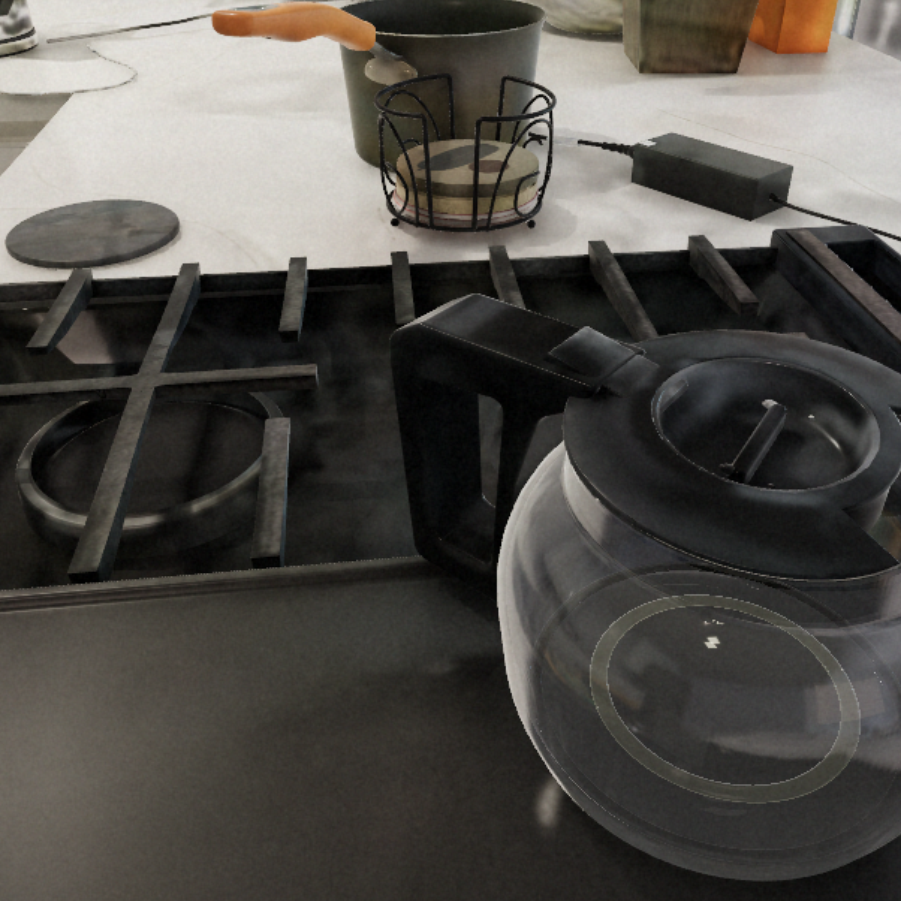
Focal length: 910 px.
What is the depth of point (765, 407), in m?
0.24
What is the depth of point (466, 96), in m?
0.69
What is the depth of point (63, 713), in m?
0.26
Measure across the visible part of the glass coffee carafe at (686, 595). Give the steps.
Physical size ≈ 13.0 cm
Edges: (652, 855), (721, 329)
Size in pixels = sqrt((721 - 652)^2 + (855 - 329)^2) = 531 px
